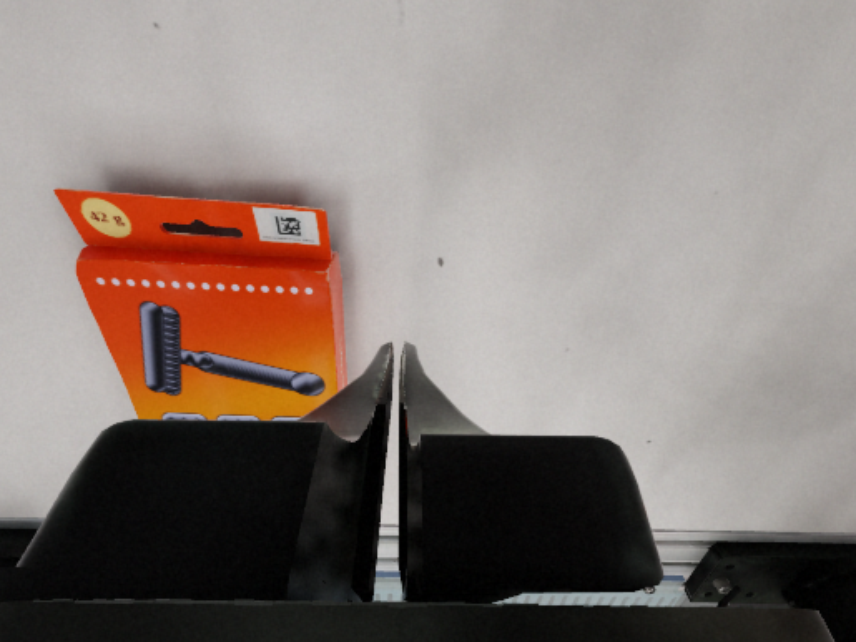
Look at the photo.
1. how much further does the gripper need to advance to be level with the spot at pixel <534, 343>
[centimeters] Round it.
roughly 3 centimeters
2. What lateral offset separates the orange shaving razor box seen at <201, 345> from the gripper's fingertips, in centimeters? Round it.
9 centimeters to the left
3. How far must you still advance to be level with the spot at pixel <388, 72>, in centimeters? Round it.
roughly 8 centimeters
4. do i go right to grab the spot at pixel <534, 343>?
yes
